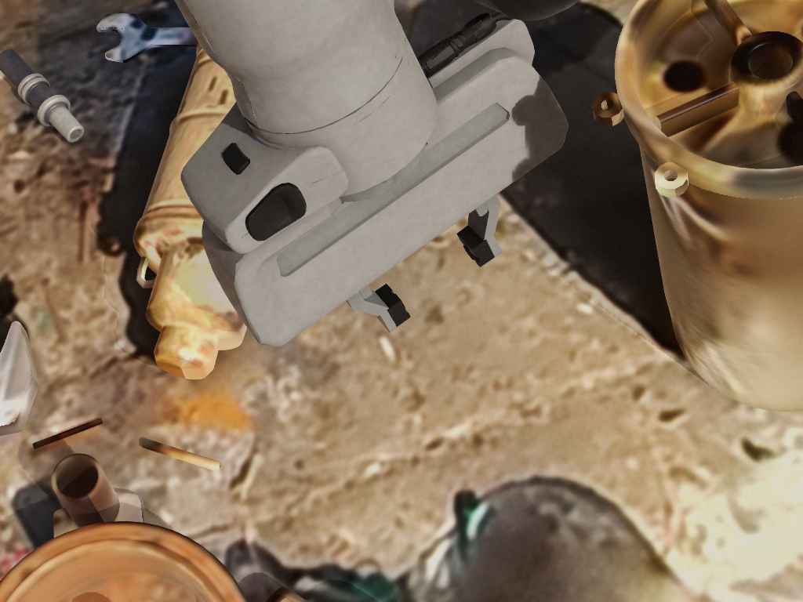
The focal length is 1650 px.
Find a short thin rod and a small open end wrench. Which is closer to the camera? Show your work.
Short thin rod: at (178, 455), depth ≈ 95.4 cm
Small open end wrench: at (143, 41), depth ≈ 109.2 cm
Comparison: 95.4 < 109.2
Answer: short thin rod
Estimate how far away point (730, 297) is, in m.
0.848
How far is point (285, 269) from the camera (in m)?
0.836
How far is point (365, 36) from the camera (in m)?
0.758
